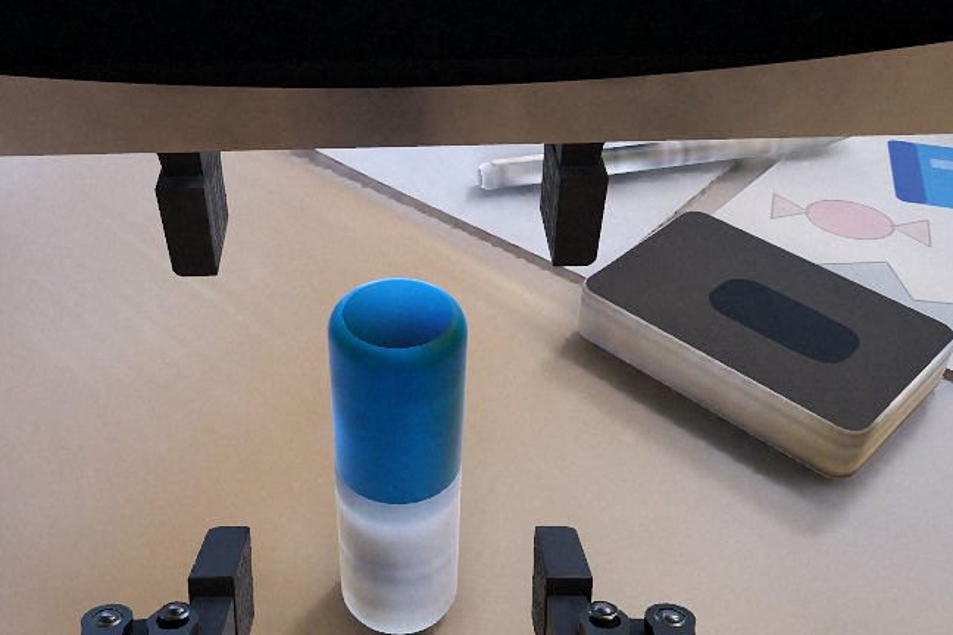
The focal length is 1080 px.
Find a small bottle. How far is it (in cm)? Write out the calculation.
Position in the image: (419, 579)
Edge pixels: (338, 542), (458, 547)
Span in the image = √((458 - 338)² + (547 - 542)²) = 120 px
True span ≈ 2.6 cm
Depth = focal length × true span / span in the image = 1080 × 2.6 / 120 = 23.4 cm
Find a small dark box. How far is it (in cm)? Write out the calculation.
Position in the image: (786, 379)
Edge pixels: (608, 261), (911, 412)
Span in the image = √((911 - 608)² + (412 - 261)²) = 339 px
True span ≈ 9.0 cm
Depth = focal length × true span / span in the image = 1080 × 9.0 / 339 = 28.7 cm
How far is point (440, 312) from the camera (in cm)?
19.8
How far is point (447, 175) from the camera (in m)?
0.385
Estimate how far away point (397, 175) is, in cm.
38.5
